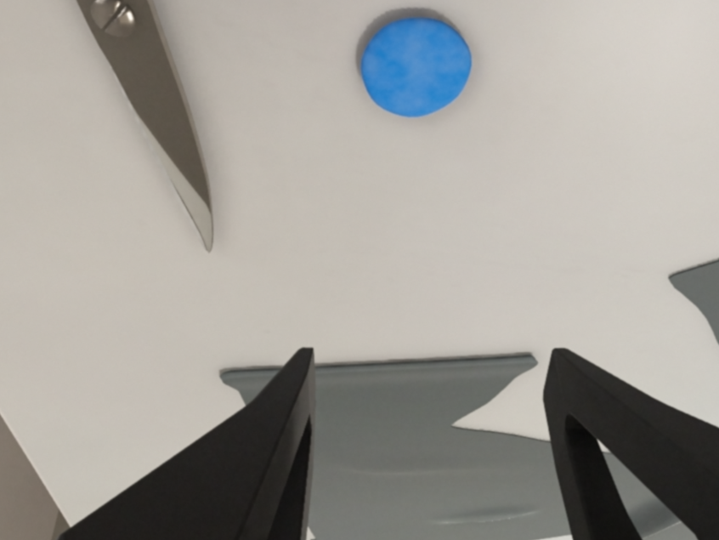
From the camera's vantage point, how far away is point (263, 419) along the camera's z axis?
0.09m

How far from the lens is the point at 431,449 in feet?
1.43

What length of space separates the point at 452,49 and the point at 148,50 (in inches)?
3.38

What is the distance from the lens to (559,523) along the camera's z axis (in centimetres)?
58.5

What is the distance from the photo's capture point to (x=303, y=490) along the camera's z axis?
0.12m

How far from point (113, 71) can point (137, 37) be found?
0.02 metres

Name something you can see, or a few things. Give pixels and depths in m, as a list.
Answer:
- black handled scissors (133, 48): 0.183 m

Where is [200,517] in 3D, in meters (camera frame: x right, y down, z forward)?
(-0.017, 0.027, 0.067)

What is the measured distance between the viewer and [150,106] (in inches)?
7.85

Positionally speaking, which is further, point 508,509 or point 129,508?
point 508,509

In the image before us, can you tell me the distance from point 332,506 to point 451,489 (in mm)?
107

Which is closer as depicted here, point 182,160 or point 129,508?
point 129,508

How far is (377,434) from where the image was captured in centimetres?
41.6

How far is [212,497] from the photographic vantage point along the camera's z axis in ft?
0.23

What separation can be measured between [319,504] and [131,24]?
1.475 feet

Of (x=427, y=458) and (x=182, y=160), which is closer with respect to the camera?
(x=182, y=160)

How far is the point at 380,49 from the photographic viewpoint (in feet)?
0.61

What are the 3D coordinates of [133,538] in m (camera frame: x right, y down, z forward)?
(-0.023, 0.027, 0.063)
